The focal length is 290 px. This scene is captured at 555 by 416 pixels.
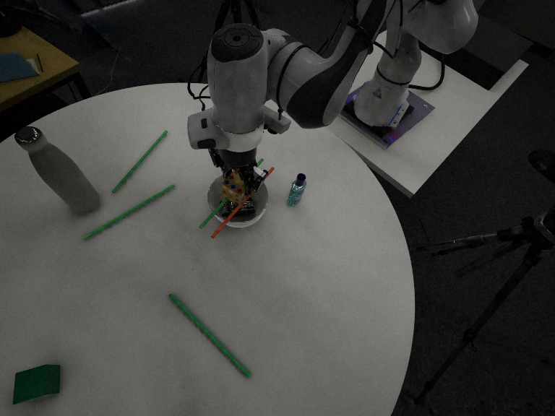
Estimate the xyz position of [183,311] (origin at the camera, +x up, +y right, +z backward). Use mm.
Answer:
(-230, -208, -647)

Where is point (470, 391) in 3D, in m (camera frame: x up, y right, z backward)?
(-0.831, 0.877, -1.321)

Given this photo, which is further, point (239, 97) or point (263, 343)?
point (263, 343)

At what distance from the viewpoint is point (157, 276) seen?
0.68 meters

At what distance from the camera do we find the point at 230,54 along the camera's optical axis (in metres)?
0.37

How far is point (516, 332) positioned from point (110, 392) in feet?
5.95

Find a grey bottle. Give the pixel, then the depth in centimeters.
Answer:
[47,157], 57.1 centimeters

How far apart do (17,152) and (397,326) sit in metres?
1.09

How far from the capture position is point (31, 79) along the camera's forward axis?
0.94m

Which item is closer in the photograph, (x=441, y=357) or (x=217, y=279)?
(x=217, y=279)

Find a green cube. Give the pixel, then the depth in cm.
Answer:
(36, 387), 51.4 cm

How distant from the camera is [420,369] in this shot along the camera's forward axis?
1340 mm

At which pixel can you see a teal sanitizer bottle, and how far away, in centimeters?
(295, 191), 75.1 centimeters

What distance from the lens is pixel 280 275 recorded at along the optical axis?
0.72 m

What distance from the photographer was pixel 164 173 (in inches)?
32.42

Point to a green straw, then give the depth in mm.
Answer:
(204,328), 633 mm

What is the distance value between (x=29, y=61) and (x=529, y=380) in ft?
7.99

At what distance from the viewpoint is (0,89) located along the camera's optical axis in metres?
0.90

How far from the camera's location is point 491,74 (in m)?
1.19

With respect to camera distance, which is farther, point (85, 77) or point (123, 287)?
point (85, 77)

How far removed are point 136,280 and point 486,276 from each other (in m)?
1.77
